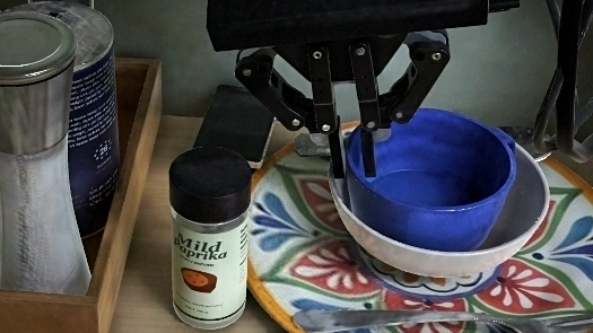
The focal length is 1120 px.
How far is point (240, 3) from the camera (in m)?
0.573
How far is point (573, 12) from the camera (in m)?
0.385
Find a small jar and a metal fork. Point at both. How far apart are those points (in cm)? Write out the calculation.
Small jar: pixel (221, 261), depth ≈ 67.2 cm
Metal fork: pixel (311, 316), depth ≈ 69.3 cm
Gap in the image plane ≈ 6.6 cm
Depth gap = 69.3 − 67.2 = 2.1 cm
Straight-line distance = √(gap in the image plane² + depth gap²) = √(6.6² + 2.1²) = 6.9 cm
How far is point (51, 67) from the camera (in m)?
0.586
